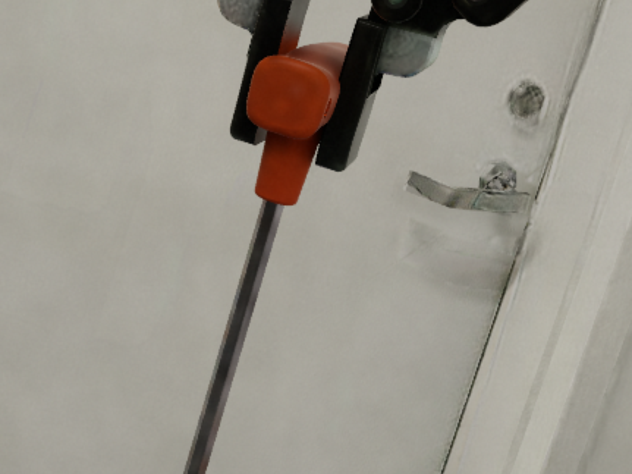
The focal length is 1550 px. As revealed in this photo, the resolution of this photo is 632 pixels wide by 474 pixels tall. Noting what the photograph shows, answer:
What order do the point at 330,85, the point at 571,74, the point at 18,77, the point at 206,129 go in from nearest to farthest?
the point at 330,85, the point at 18,77, the point at 206,129, the point at 571,74

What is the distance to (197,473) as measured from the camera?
0.397 metres

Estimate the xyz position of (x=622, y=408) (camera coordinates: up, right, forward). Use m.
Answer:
(-0.185, 0.330, 1.671)

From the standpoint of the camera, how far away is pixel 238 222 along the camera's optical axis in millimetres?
1515

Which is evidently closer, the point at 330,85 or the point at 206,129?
the point at 330,85

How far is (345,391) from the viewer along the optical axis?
5.417 feet

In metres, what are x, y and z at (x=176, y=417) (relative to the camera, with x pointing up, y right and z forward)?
(-0.182, -0.141, 1.563)

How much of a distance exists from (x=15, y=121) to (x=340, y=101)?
1042 mm

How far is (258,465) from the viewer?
64.29 inches

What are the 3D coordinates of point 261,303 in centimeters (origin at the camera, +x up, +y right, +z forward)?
(-6.7, -5.5, 156.2)

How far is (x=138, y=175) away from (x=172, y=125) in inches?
2.22

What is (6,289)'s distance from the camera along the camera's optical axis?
4.679 ft

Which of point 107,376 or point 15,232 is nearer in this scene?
point 15,232

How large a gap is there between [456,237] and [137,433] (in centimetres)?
39.6

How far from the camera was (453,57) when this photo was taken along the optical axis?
156.4 cm

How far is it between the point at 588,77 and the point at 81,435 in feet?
2.096

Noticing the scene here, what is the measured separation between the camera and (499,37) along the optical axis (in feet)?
5.187

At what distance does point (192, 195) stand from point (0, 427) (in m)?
0.287

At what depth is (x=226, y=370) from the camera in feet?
1.281

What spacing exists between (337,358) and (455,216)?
0.195 metres

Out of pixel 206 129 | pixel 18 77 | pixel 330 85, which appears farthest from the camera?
pixel 206 129

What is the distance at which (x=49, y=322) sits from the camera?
1458mm
